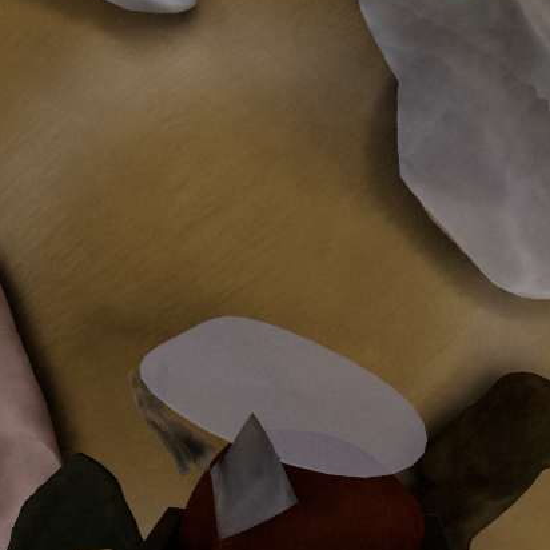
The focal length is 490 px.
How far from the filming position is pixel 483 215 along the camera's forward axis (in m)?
0.18

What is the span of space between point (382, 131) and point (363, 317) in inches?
3.35

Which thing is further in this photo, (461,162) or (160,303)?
(160,303)

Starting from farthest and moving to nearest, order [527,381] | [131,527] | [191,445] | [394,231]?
1. [394,231]
2. [527,381]
3. [131,527]
4. [191,445]

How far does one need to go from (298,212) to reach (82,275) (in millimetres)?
112

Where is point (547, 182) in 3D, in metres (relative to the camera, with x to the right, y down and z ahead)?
(0.111, -0.037, 0.173)

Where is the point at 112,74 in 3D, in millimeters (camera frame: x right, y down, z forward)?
(-85, -99, 223)

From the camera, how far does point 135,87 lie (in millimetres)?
222

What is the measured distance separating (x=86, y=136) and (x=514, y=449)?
242 mm

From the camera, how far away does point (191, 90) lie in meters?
0.22

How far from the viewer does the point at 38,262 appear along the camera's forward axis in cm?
23.3

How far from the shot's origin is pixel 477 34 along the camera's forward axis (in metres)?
0.18

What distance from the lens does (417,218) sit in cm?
21.1

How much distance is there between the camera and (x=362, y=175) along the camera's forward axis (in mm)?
212

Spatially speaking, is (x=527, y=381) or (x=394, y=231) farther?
(x=394, y=231)

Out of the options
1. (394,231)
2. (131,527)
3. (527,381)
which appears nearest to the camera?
(131,527)

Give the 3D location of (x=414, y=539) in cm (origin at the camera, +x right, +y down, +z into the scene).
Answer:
(3.1, 6.4, 10.0)

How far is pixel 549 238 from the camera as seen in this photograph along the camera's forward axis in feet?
0.58

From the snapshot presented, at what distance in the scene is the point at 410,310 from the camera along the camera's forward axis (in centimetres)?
21.4

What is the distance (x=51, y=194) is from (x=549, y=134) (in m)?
0.23

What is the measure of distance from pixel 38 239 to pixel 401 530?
0.706 feet

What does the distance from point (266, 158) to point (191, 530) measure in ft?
0.53
